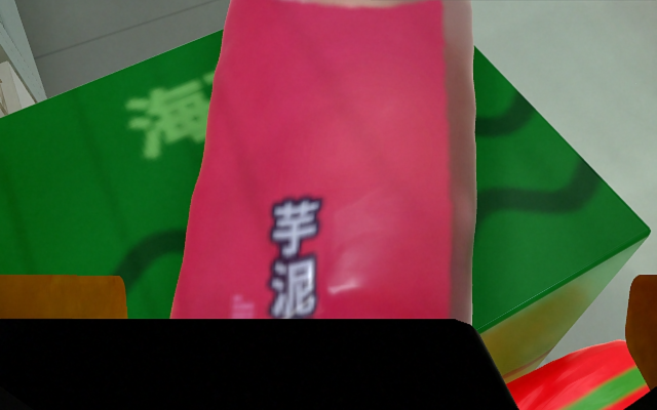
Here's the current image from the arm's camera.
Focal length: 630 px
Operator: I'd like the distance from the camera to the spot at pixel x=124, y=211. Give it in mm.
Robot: About 207 mm.
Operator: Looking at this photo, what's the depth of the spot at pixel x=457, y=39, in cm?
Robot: About 19.1 cm.
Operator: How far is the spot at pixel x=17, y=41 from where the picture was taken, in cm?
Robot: About 64.2 cm.
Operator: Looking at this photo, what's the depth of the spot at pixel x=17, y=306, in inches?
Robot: About 3.2 in.
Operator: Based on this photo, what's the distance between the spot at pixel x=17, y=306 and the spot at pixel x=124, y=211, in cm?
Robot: About 12.8 cm.
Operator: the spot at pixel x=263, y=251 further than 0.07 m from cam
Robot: Yes.
